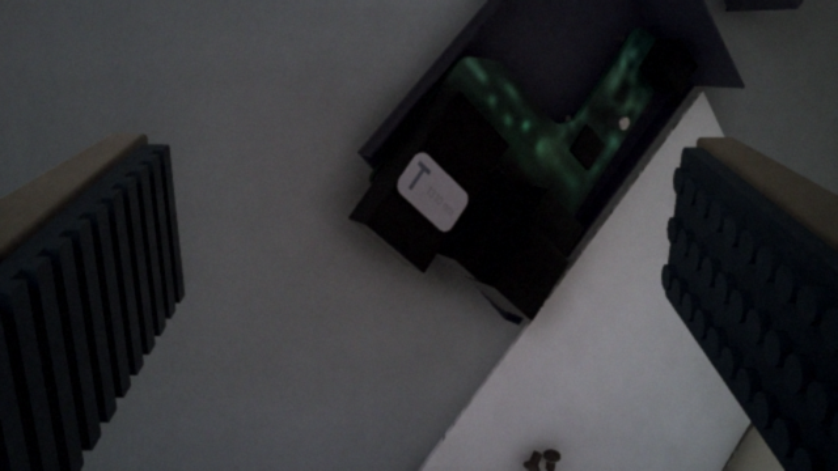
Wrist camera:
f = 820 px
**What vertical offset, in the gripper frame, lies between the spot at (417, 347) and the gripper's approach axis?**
down 0.073 m

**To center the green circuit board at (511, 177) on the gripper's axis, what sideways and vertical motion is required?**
right 0.025 m, down 0.030 m

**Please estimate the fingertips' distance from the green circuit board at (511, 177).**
around 0.118 m

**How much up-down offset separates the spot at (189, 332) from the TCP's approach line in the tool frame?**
down 0.052 m

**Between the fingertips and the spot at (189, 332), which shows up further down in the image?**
the spot at (189, 332)

